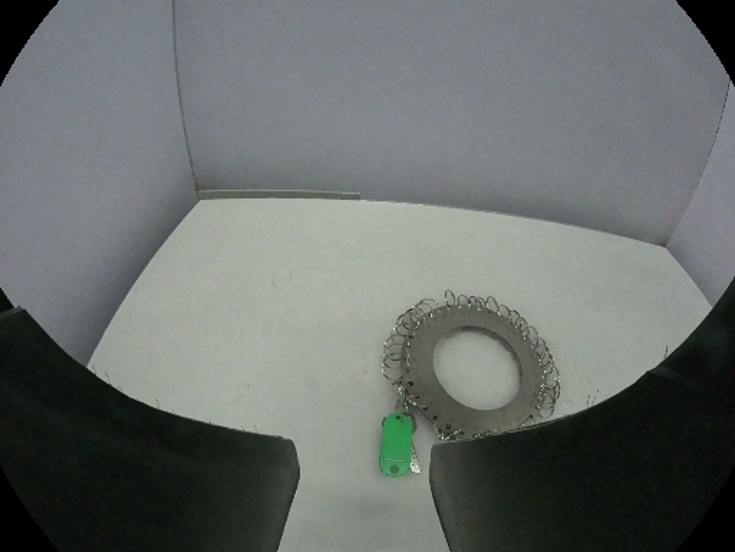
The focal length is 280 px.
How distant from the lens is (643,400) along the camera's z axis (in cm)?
1.2

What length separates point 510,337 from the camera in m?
0.25

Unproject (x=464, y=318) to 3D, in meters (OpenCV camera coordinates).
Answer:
(0.093, 0.041, 0.261)

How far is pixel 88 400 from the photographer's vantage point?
14 millimetres

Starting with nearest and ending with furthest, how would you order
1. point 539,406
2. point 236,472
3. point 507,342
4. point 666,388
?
point 666,388
point 236,472
point 539,406
point 507,342

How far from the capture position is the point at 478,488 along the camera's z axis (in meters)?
0.04

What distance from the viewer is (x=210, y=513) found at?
0.03 meters

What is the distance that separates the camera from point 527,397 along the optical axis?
0.20 metres

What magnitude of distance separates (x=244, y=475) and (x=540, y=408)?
23.9 centimetres

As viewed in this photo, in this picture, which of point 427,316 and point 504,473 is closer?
point 504,473

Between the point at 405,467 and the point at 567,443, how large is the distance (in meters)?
0.18

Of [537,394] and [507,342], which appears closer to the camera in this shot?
[537,394]

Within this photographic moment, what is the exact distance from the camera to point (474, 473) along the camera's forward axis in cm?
3.9

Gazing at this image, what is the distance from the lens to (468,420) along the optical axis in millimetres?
186

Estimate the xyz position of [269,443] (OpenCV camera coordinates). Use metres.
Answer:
(-0.021, 0.036, 0.051)

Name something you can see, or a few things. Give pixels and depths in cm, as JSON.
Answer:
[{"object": "grey round keyring", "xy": [530, 397], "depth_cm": 20.0}]

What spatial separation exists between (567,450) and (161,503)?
43 mm
